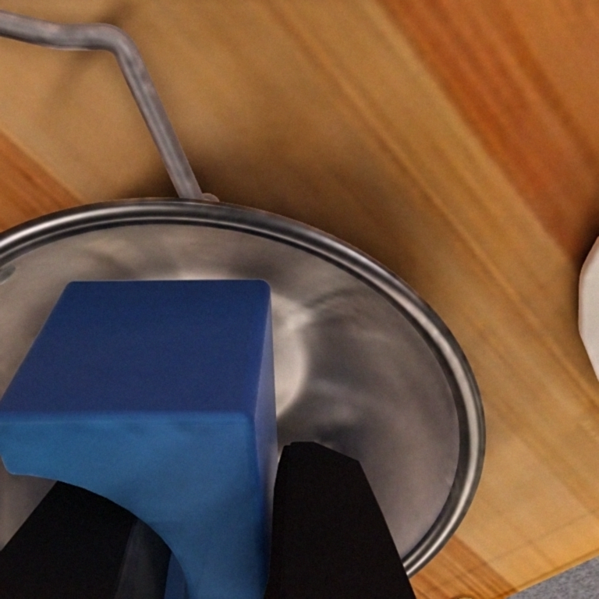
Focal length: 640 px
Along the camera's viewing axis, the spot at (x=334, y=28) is 9.8 centimetres out.
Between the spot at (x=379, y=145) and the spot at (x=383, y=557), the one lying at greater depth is the spot at (x=379, y=145).
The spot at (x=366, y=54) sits 10.0 centimetres from the camera.
